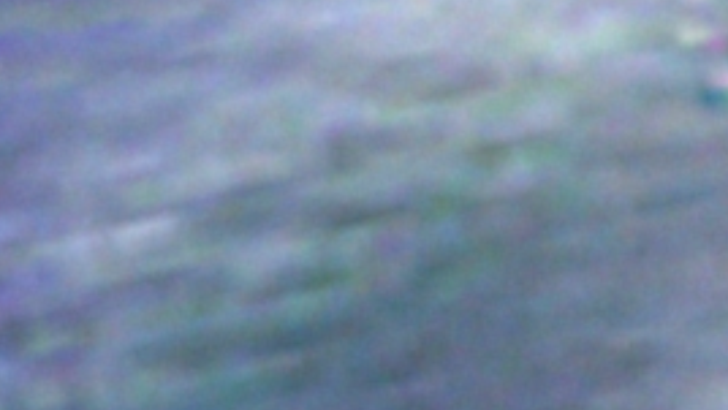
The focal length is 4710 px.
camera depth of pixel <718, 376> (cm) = 48.9
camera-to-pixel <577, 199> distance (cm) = 50.6
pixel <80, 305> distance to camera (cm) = 50.2
